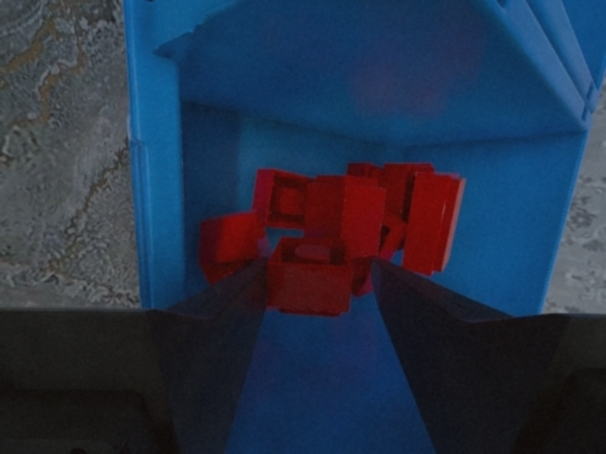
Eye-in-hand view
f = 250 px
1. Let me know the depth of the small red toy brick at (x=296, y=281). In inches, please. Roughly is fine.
Seen from the camera, the small red toy brick at (x=296, y=281) lies at a depth of 4 inches.
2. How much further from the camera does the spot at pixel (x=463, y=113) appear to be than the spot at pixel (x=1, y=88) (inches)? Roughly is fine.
Along the optical axis, the spot at pixel (x=463, y=113) lies beyond the spot at pixel (x=1, y=88) by 1 inch.
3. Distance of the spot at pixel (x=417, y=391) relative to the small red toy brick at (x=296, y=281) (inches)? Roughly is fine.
The Euclidean distance from the small red toy brick at (x=296, y=281) to the spot at pixel (x=417, y=391) measures 2 inches.
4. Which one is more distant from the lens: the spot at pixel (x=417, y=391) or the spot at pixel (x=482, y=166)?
Depth comparison of the spot at pixel (x=417, y=391) and the spot at pixel (x=482, y=166): the farther is the spot at pixel (x=482, y=166).
